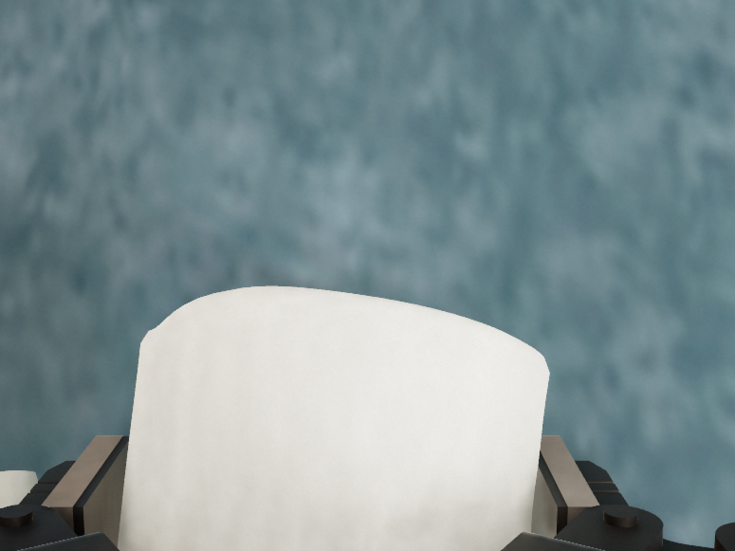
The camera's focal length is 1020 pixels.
What's the distance from my viewpoint to the spot at pixel [509, 158] in m?
Answer: 0.234 metres
Which has more distance from the camera: the spot at pixel [411, 348] or the spot at pixel [412, 205]?
Answer: The spot at pixel [412, 205]
Distance from camera to the spot at pixel [617, 462]: does it exceed 0.46 metres? Answer yes or no.
Answer: No
In this picture, how far from the camera is the spot at pixel [513, 361] in m?
Answer: 0.156 metres
distance camera the spot at pixel [685, 65]
Measure in m.
Answer: 0.226 metres
